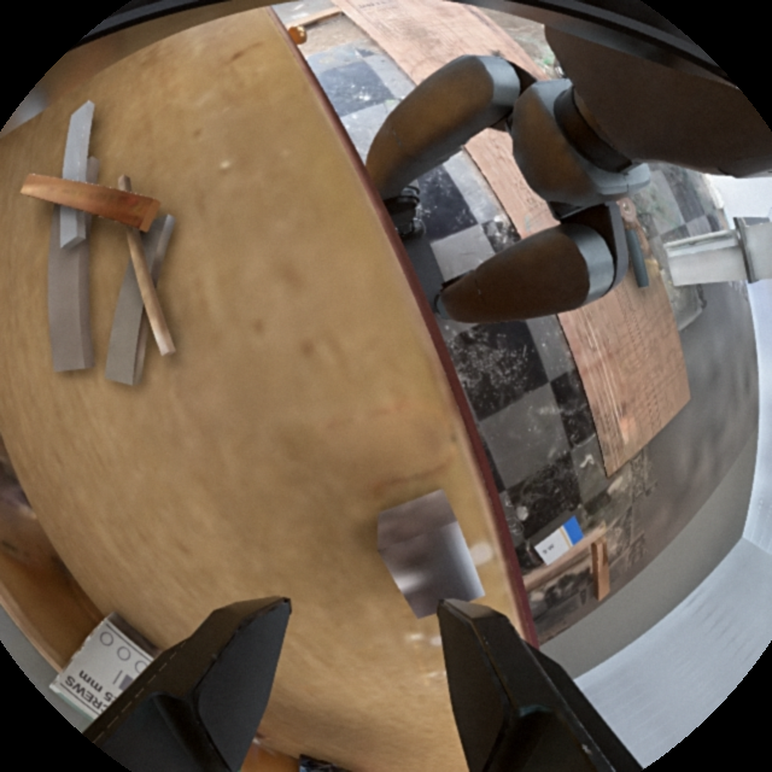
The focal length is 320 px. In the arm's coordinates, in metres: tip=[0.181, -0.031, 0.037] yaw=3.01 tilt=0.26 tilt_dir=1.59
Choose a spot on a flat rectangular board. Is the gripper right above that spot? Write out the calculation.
Flat rectangular board: pixel (66, 286)
Going straight down, the gripper lands at: (369, 487)
Offset right in the picture ≈ -0.186 m
Offset up in the picture ≈ 0.115 m
Picture right, in the arm's axes = (cos(yaw), sin(yaw)) = (cos(3.01), sin(3.01)) = (-0.991, 0.131)
Picture up, in the arm's axes = (-sin(yaw), cos(yaw)) = (-0.131, -0.991)
Move = offset right * picture right + offset up * picture up = -0.186 * (-0.991, 0.131) + 0.115 * (-0.131, -0.991) = (0.169, -0.138) m
Target = tip + move = (0.181, -0.031) + (0.169, -0.138) = (0.350, -0.169) m
Distance to move = sqrt(0.169^2 + (-0.138)^2) = 0.218 m
Lined up (within 0.02 m)? 0.218 >= 0.02, so no
